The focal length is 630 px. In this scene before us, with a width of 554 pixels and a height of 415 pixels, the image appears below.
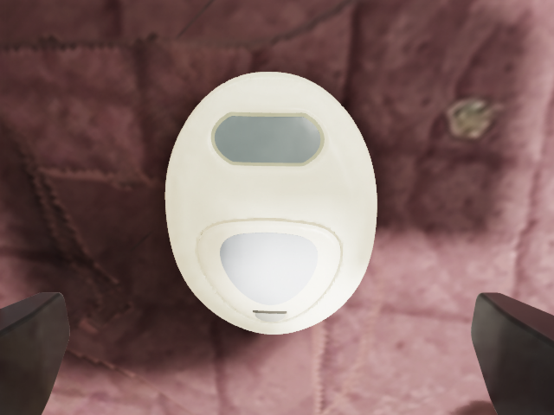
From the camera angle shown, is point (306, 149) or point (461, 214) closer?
point (306, 149)

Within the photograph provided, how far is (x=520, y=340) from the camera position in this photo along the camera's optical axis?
0.326 ft

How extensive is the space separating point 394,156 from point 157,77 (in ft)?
0.211

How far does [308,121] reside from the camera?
0.146 metres

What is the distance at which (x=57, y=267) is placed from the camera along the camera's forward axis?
189 millimetres

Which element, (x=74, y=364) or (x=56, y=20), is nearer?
(x=56, y=20)

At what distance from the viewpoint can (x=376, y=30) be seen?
0.499ft

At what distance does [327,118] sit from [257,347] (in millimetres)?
86

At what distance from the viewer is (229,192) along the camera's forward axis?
0.154 metres

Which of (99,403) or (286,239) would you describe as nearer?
(286,239)

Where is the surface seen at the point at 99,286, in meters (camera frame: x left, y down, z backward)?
(0.053, 0.024, -0.191)

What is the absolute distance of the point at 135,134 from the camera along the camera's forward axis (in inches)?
6.61

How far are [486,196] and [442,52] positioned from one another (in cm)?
4.2

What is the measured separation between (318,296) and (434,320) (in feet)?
0.146

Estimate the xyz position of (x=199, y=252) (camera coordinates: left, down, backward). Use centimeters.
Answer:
(2.0, 1.1, -16.3)

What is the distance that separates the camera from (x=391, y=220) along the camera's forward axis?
0.176 meters

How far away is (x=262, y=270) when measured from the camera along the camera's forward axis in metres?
0.163
